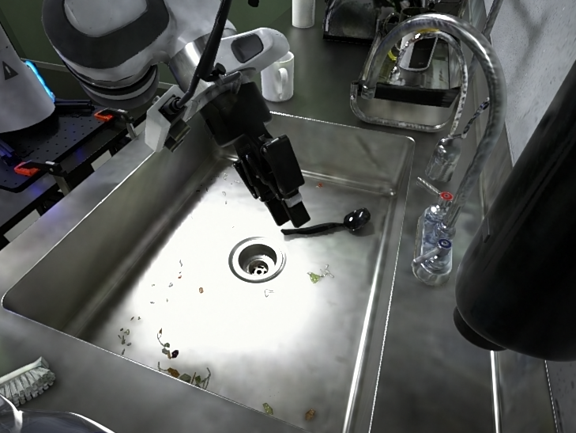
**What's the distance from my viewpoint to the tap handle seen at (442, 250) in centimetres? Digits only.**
47.1

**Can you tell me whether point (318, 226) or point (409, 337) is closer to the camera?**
point (409, 337)

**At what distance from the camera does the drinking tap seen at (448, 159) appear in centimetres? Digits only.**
63.2

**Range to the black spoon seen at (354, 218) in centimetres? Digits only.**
81.6

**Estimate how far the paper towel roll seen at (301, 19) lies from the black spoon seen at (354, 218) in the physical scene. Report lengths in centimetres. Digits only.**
88.3

